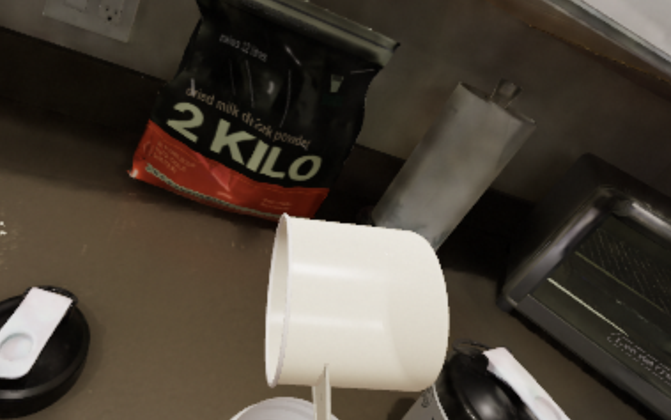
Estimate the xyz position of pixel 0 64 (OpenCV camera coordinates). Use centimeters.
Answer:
(-49.2, -21.5, 48.7)

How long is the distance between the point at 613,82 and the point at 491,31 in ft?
1.102

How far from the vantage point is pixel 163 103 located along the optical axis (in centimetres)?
47.3

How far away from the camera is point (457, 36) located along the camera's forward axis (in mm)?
702

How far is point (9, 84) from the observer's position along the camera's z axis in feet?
1.668

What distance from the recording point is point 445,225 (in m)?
0.705

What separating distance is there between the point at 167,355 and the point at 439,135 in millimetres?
482

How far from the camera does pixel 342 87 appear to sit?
533 mm

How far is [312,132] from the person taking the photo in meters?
0.518

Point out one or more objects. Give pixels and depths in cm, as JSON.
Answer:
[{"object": "paper towel roll", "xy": [416, 204], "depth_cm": 68.9}, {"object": "black bottle lid", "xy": [23, 346], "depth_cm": 29.7}, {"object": "white plastic scoop", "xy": [390, 334], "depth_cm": 11.2}]

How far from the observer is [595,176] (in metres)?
0.741

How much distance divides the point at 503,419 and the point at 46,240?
457mm

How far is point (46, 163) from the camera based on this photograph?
1.571ft

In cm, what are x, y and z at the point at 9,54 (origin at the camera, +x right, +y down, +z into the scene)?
(-47.5, -22.8, 48.1)

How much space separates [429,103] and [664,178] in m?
0.709
